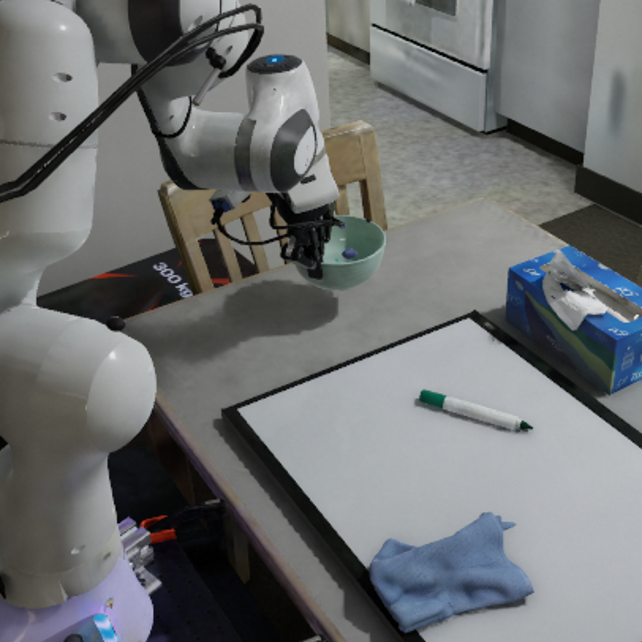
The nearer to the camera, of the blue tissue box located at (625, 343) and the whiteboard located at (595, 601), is the whiteboard.
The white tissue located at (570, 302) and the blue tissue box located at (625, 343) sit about 9.6 centimetres from each other.
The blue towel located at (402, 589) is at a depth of 105.4 centimetres.
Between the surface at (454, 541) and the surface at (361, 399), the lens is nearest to the surface at (454, 541).
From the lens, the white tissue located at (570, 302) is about 136.9 centimetres away.
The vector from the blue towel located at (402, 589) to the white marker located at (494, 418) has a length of 31.4 centimetres.
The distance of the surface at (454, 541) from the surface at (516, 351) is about 42.1 centimetres.
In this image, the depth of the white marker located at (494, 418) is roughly 128.8 centimetres.
